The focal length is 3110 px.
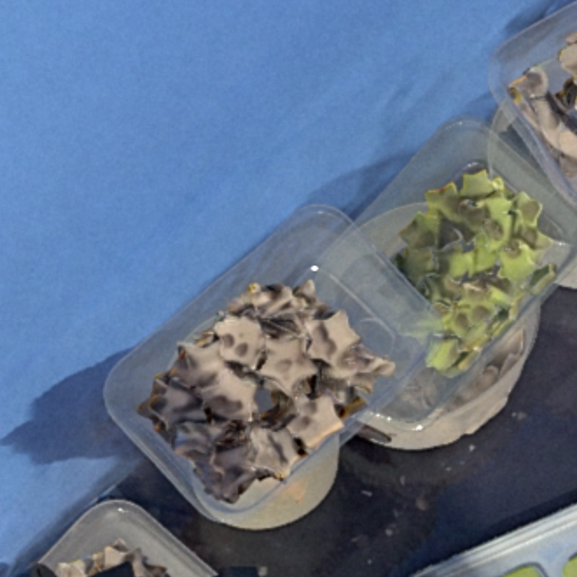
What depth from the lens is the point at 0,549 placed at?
199.0 centimetres

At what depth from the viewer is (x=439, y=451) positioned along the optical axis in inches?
81.38

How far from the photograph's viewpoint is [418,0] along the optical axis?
5.996 feet

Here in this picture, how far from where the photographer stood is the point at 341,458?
2.068 metres

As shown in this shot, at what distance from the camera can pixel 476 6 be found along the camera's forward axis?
6.266ft

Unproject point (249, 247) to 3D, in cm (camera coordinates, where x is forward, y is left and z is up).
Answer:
(192.2, 2.4, 2.5)

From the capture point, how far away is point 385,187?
6.681ft

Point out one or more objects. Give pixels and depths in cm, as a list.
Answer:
- green cookies (483, 301): 201.7 cm
- brown star cookies (221, 410): 189.8 cm

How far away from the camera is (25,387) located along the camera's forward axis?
1.809m

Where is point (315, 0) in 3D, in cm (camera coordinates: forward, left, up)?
(170.8, -1.5, 15.8)

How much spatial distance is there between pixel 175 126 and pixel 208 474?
0.906 ft

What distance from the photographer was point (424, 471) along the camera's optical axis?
2.062 metres
